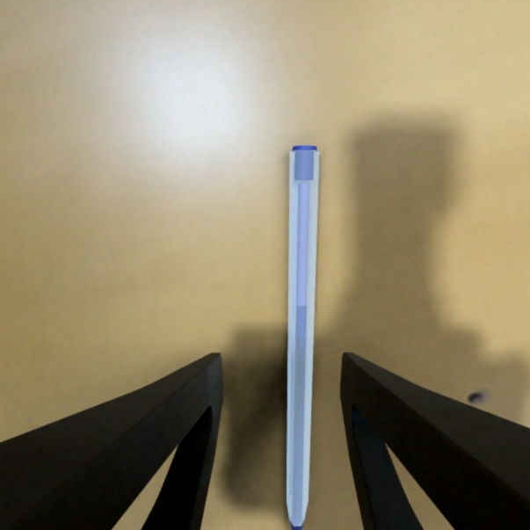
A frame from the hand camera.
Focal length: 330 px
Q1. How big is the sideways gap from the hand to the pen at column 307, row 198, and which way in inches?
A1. Right by 0.3 in

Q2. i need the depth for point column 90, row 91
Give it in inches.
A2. Approx. 3.5 in

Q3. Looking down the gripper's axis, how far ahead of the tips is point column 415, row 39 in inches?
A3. Approx. 0.9 in

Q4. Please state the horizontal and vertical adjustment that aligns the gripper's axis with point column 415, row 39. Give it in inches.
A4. Right by 1.4 in, up by 3.4 in

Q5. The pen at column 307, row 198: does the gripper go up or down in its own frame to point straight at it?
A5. Up

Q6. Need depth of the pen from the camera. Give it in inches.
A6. Approx. 3.5 in

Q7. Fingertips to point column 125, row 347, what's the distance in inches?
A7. Approx. 2.2 in

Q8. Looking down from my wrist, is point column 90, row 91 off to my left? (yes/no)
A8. Yes

